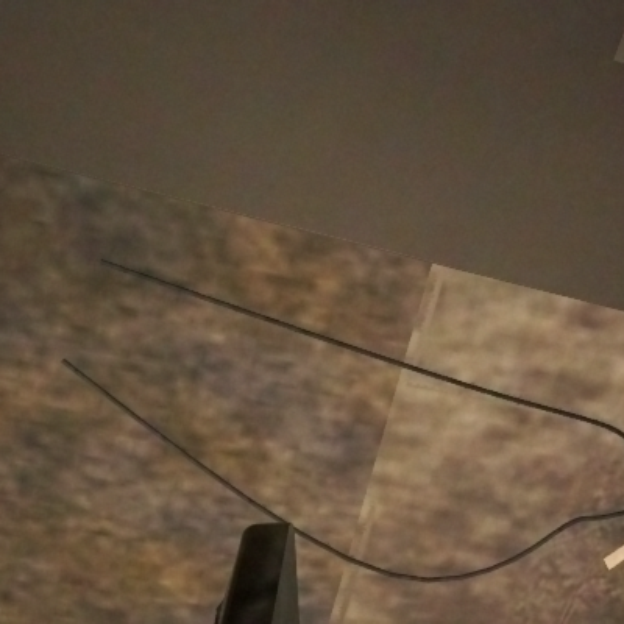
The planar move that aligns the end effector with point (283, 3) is 7.7 cm left and 8.4 cm up.
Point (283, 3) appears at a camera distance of 49.9 cm.
